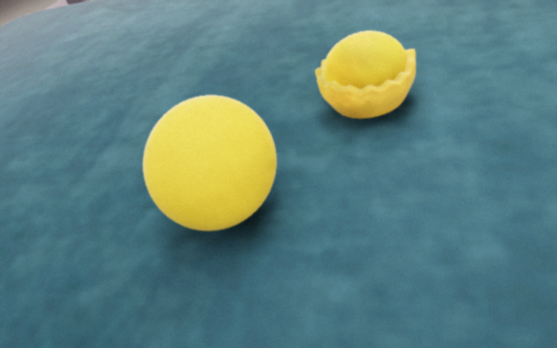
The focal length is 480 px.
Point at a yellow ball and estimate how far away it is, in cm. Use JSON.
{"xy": [183, 162], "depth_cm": 15.8}
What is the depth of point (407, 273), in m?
0.150
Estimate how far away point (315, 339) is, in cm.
14.0
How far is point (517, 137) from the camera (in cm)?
18.8
